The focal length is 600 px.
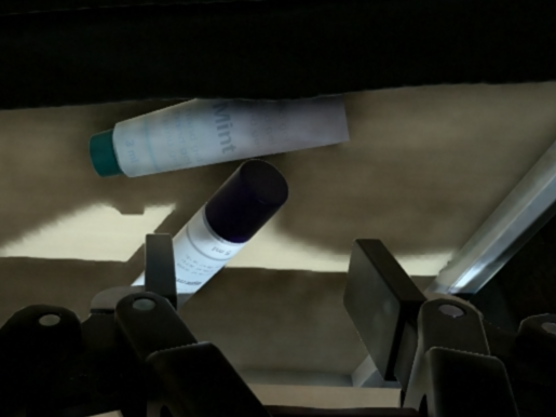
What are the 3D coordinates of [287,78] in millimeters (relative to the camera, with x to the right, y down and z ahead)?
(2, -30, 148)

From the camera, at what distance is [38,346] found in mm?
101

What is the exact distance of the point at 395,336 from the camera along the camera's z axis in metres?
0.141

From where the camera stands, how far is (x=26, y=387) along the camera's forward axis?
9.3cm

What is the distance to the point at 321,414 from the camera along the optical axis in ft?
0.323

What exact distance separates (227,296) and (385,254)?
102mm

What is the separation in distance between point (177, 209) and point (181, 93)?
0.062m

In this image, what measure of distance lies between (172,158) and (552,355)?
97 millimetres

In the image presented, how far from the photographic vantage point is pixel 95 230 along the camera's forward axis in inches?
8.08

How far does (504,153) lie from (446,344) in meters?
0.097

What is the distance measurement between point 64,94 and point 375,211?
11.3 cm

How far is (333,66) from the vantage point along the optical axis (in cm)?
14.7

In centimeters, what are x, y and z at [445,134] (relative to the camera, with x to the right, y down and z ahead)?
(4.7, -2.1, 18.9)

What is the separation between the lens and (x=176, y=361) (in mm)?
95

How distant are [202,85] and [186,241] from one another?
59mm

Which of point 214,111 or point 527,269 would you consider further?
point 527,269

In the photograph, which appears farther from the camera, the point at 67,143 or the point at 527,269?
the point at 527,269

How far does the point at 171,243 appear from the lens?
154 mm

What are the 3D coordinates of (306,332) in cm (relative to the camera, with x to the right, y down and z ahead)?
(1.2, 5.7, 28.0)

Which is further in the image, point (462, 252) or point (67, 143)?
point (462, 252)

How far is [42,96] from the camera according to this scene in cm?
14.4
